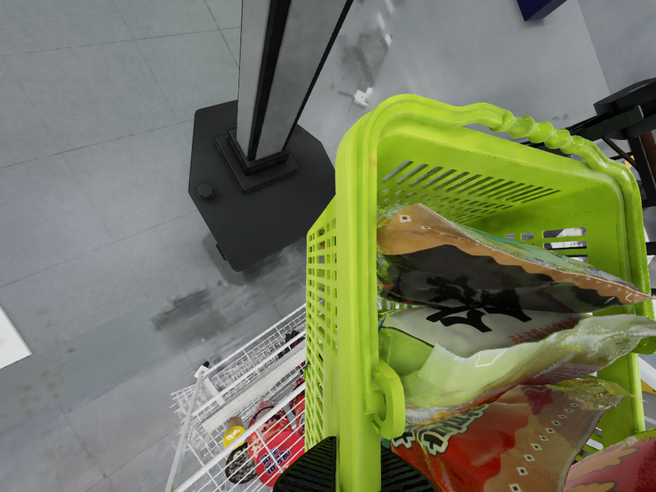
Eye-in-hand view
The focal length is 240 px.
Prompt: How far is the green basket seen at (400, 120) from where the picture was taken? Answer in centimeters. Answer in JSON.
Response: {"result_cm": 11.4}

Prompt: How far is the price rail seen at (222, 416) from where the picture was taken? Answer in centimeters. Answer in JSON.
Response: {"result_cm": 73.2}

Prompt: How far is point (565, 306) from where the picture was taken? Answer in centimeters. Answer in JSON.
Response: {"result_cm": 14.3}

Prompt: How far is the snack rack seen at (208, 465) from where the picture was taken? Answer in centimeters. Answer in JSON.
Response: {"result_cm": 49.0}

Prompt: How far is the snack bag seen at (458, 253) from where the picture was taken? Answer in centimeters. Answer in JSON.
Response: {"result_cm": 11.4}

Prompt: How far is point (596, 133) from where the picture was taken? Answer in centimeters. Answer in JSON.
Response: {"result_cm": 31.9}

